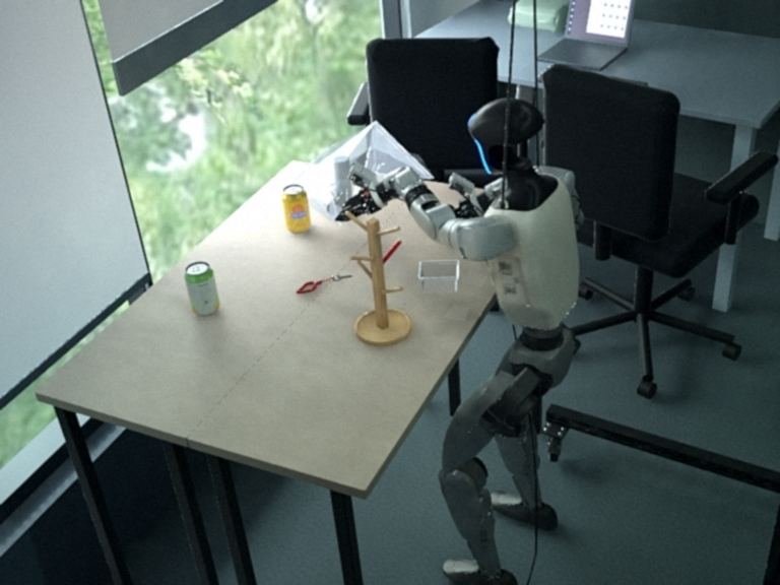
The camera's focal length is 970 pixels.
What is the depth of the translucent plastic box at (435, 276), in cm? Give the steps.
True size ≈ 9.5 cm
Edge pixels: (418, 276), (458, 276)
Size in pixels = 458 − 418 = 40 px
Distance = focal length × true size ÷ size in pixels = 970 × 9.5 ÷ 40 = 230.4 cm
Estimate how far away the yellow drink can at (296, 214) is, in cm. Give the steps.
True size ≈ 12.7 cm
Edge pixels: (292, 183), (299, 233)
Size in pixels = √((299 − 292)² + (233 − 183)²) = 50 px
Distance = focal length × true size ÷ size in pixels = 970 × 12.7 ÷ 50 = 246.4 cm
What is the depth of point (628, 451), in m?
2.87
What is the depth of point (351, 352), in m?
2.06
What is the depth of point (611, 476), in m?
2.79
